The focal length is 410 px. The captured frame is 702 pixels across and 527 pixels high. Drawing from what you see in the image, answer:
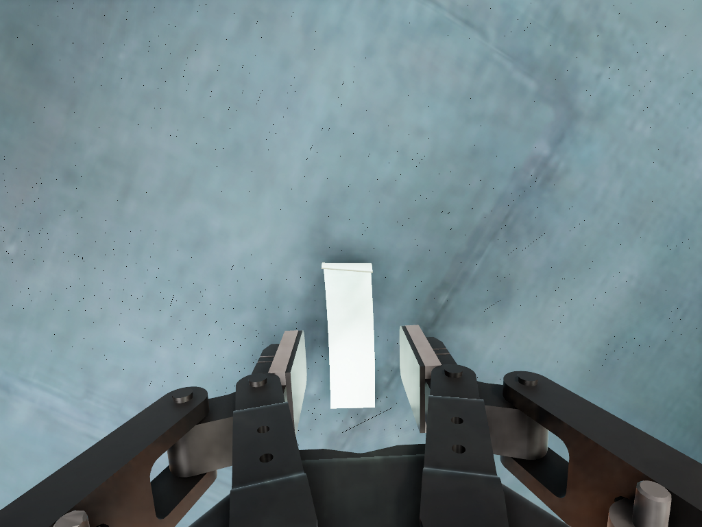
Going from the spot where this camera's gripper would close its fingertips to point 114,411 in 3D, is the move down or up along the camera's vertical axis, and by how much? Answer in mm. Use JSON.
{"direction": "down", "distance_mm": 29}

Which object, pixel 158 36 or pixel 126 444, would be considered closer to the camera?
pixel 126 444

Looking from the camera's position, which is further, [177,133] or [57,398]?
[57,398]

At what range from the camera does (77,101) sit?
5.95 inches

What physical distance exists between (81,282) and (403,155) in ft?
0.452

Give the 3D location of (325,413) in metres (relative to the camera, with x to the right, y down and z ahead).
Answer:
(-0.011, 0.066, 0.181)

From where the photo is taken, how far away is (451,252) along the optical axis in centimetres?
16.7

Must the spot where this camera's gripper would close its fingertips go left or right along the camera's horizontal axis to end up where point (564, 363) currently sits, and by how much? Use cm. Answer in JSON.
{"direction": "right", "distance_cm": 9.2}

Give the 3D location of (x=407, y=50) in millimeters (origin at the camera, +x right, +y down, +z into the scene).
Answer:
(21, -78, 151)

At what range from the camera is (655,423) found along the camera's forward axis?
186mm

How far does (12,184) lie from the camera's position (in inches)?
6.16

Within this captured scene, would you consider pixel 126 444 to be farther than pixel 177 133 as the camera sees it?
No

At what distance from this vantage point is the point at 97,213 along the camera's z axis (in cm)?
16.0

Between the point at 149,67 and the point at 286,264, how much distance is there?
8.7 centimetres

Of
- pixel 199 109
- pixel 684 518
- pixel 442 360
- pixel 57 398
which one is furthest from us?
pixel 57 398

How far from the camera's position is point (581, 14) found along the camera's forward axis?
150 millimetres

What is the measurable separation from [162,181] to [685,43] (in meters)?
0.203

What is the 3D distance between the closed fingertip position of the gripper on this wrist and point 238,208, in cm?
7.3

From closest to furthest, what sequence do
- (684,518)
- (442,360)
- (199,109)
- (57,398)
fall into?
(684,518) < (442,360) < (199,109) < (57,398)

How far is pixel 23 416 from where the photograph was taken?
177 millimetres

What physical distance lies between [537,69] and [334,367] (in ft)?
0.461

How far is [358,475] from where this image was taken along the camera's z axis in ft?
0.255

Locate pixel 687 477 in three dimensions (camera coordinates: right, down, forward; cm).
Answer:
(6.0, 3.8, 7.3)

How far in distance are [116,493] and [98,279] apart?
109mm

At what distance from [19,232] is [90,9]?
88 mm

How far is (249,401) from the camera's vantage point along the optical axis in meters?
0.103

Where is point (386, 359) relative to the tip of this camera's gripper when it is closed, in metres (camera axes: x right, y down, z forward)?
(0.015, 0.006, 0.023)
